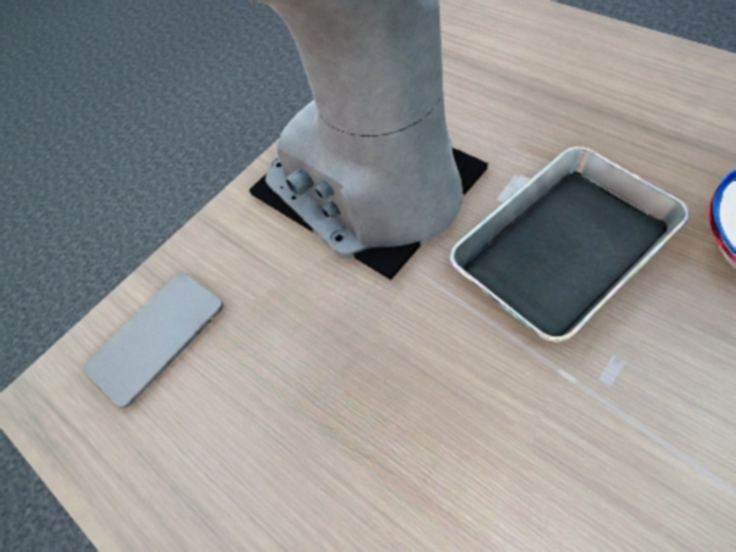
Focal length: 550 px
Q1. Let me check the distance from the grey tray at <490, 229> to the white dish at <728, 256>. (Unit: m)
A1. 0.2 meters.

Q2. Quick one: depth of the white dish at <728, 256> in m?
A2. 0.5 meters.

Q3. the depth at the grey rectangular slab at <196, 308> in m?
A3. 0.5 meters.

Q4. Report the depth value at pixel <227, 76>. (Unit: m)
A4. 2.0 meters.

